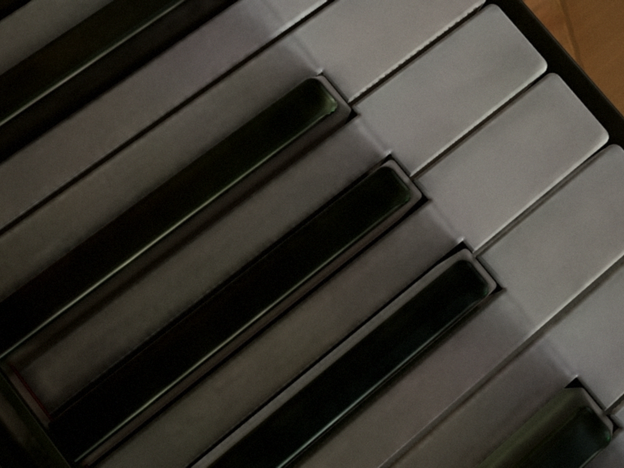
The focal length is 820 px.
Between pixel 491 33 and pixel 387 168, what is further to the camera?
pixel 491 33

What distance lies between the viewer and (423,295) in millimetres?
179

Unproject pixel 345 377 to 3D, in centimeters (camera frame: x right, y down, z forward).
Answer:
(0.7, 3.0, 17.3)

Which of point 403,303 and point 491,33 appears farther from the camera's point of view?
point 491,33

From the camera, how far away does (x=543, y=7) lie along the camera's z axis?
110.2cm

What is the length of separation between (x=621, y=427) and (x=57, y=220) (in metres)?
0.138

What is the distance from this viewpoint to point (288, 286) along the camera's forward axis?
17.6 centimetres

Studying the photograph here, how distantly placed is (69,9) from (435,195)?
3.87 inches

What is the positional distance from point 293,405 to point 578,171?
0.092 m

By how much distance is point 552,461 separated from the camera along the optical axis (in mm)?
175

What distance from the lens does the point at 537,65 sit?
0.680ft

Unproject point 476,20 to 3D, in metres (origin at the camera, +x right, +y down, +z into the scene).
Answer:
(0.042, -0.054, 0.208)

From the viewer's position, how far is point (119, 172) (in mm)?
188

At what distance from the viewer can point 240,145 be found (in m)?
0.181

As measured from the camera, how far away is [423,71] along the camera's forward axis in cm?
20.3

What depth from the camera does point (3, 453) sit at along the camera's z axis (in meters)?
0.135

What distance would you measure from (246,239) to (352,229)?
0.084 feet

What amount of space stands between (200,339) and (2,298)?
0.046 meters

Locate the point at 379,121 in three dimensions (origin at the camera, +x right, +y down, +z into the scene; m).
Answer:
(0.016, -0.027, 0.199)

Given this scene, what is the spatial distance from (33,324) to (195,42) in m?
0.077

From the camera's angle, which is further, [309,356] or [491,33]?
[491,33]
